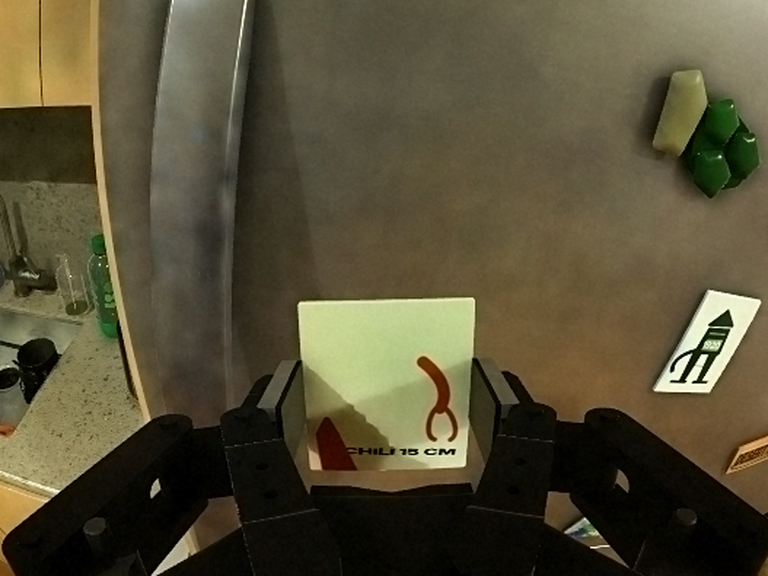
Estimate the flat rectangular block near (404, 357)'s real width, not how big it looks in the image.
Answer: 5.4 centimetres
camera to the green magnet near (730, 164) distance pls
Answer: Roughly 18.5 centimetres.
what depth is the black container at
Answer: That's 86.0 centimetres.
